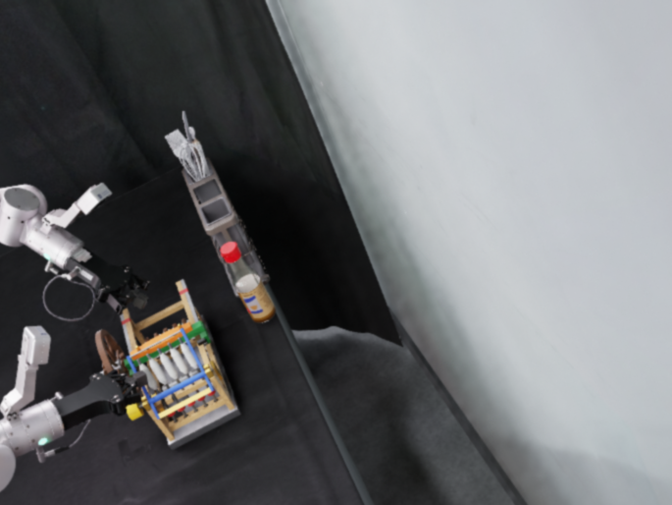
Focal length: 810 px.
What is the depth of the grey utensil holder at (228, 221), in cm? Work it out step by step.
Real size ≈ 6.2 cm
Edges: (203, 226), (235, 210)
Size in the image = sqrt((235 - 203)^2 + (226 - 210)^2) = 36 px
Depth = focal length * real size / size in the image = 810 * 6.2 / 36 = 139.5 cm
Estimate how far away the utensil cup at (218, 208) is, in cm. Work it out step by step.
Real size ≈ 5.1 cm
Edges: (202, 217), (228, 204)
Size in the image = sqrt((228 - 202)^2 + (217 - 204)^2) = 29 px
Depth = focal length * real size / size in the image = 810 * 5.1 / 29 = 142.4 cm
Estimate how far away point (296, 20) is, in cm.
152.9
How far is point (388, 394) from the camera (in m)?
2.187
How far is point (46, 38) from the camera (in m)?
1.840
